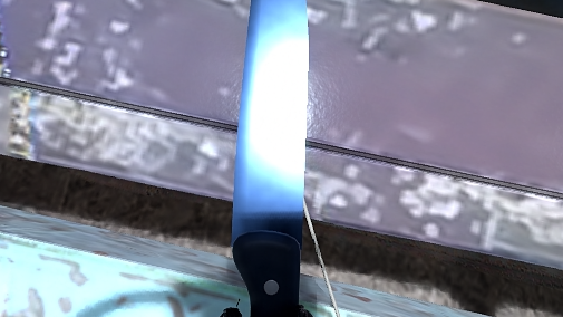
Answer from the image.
Of pixel (430, 48) and the black handled knife @ (283, 45), the more distant from the viewpoint is pixel (430, 48).
Along the camera's viewing axis, pixel (185, 286) is 0.14 metres out.
Checking pixel (290, 152) against pixel (357, 34), the one with less depth is pixel (290, 152).
Pixel (561, 304) appears at a camera distance of 0.59 metres.
Relative to the camera, pixel (79, 123) sits at a depth of 0.15 metres.
